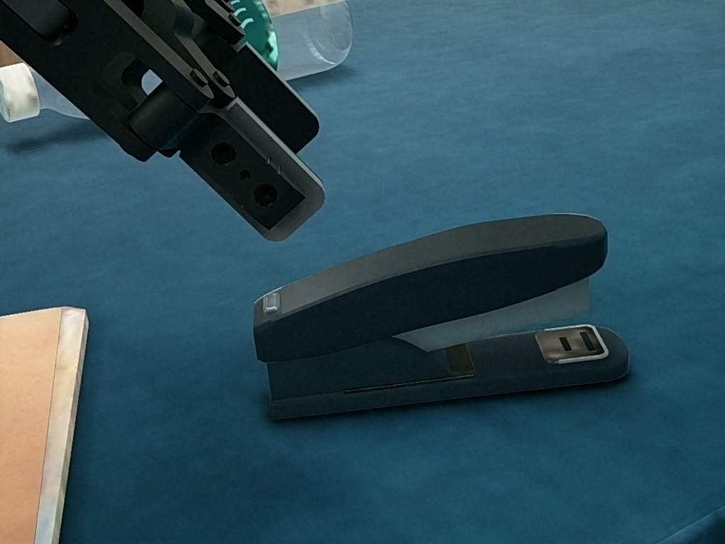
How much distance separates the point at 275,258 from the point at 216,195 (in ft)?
0.315

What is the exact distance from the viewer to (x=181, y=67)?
285 millimetres

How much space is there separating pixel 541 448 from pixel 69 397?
0.530ft

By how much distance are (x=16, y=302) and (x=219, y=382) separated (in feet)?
0.428

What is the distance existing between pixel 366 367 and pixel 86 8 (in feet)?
0.506

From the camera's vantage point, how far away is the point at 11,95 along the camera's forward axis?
0.680 meters

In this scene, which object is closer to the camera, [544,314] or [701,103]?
[544,314]

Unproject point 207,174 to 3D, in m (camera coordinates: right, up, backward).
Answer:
(-0.042, 0.027, -0.318)

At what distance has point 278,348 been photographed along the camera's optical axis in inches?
14.55

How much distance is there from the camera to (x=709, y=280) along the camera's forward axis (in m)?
0.443

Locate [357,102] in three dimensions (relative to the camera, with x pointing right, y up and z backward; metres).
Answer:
(-0.003, 0.105, -0.720)

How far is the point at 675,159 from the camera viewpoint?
22.35 inches

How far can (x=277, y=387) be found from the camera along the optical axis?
376 mm

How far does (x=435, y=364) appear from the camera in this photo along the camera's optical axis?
0.377 metres

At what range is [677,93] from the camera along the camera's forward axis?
0.667 meters

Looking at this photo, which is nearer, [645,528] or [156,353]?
[645,528]

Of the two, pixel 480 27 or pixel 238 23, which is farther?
pixel 480 27
